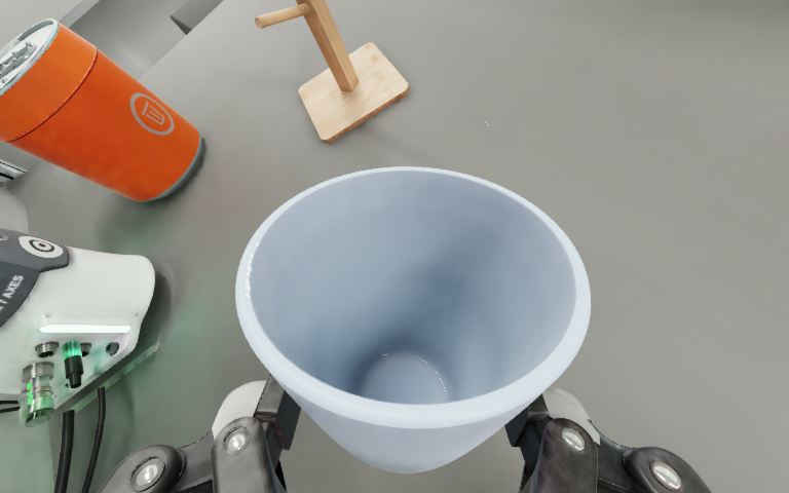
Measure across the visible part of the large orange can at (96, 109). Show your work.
True span ≈ 17.2 cm
Endpoints: (59, 167), (123, 70)
Apparent span = sqrt((123 - 59)^2 + (167 - 70)^2) = 116 px
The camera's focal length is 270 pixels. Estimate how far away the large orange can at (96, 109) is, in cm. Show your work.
Distance from the camera = focal length * true span / apparent span = 270 * 17.2 / 116 = 40.0 cm
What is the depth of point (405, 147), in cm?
38.4
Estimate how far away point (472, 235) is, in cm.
9.8
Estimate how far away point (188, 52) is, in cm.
71.7
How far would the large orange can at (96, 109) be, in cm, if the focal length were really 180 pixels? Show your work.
Distance from the camera = focal length * true span / apparent span = 180 * 17.2 / 116 = 26.7 cm
